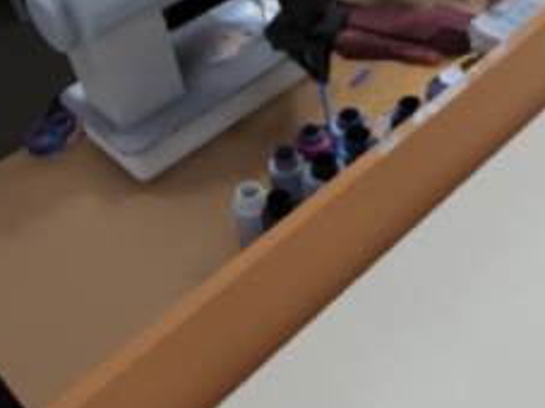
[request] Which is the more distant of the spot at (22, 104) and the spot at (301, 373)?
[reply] spot at (22, 104)
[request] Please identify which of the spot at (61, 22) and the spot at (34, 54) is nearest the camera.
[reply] spot at (61, 22)
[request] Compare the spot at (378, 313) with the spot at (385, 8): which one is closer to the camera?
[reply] spot at (378, 313)
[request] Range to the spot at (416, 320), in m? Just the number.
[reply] 0.707
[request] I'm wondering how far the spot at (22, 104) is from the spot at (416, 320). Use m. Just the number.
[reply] 1.937
